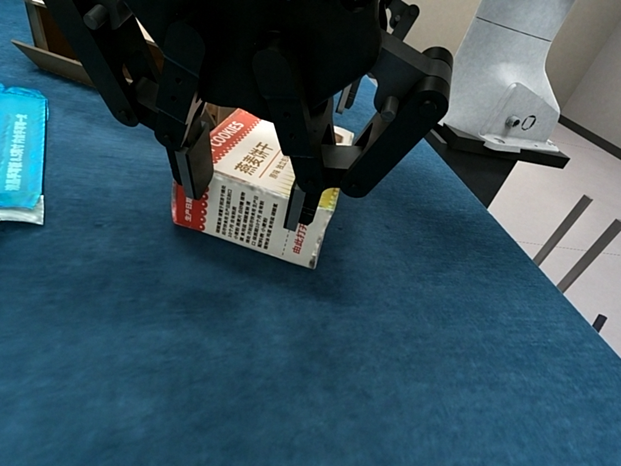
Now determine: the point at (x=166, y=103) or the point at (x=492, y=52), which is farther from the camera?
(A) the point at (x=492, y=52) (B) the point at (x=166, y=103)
A
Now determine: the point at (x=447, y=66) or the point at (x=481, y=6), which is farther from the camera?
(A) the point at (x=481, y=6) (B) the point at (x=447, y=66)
A
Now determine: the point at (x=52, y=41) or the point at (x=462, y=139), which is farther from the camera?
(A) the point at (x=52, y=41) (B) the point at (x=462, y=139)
B
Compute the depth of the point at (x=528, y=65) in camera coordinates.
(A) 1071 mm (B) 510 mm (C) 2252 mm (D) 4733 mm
B
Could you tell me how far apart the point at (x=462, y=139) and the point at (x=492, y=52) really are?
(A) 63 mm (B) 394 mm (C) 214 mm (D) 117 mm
D
